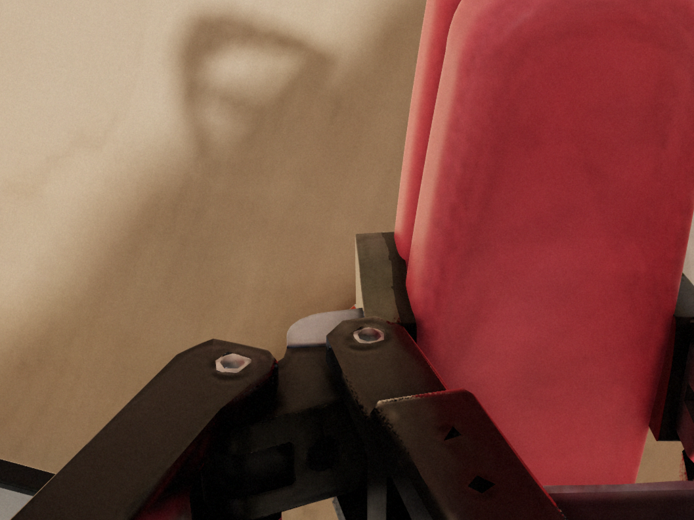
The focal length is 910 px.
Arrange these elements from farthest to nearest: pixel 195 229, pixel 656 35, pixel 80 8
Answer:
pixel 195 229
pixel 80 8
pixel 656 35

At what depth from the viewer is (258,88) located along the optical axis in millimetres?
263

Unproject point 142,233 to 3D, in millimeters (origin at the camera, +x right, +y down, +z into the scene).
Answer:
(-64, -8, 287)

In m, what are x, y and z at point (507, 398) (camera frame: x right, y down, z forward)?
(0.024, 0.021, 0.137)

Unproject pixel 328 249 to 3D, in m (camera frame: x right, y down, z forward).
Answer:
(-0.006, -0.003, 0.292)

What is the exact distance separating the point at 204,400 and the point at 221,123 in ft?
0.560

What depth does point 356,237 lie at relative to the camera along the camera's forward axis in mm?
161

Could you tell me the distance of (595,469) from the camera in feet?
0.481

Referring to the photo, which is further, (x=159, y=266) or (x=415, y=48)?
(x=159, y=266)

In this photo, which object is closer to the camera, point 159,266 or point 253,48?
point 253,48

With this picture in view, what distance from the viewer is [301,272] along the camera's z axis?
29.7cm

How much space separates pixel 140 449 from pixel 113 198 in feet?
0.627

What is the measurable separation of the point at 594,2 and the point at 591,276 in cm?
3.8

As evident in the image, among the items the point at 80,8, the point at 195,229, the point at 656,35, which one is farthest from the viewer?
the point at 195,229

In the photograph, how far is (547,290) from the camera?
0.127 meters

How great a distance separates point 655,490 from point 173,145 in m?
0.202

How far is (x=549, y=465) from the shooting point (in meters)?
0.146

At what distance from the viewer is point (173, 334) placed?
30.8 cm

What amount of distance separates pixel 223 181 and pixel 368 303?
0.149 metres

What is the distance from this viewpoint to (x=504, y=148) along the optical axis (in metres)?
0.114

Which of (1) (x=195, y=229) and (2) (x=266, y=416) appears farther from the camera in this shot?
(1) (x=195, y=229)

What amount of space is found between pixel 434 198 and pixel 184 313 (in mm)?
194

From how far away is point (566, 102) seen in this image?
111mm
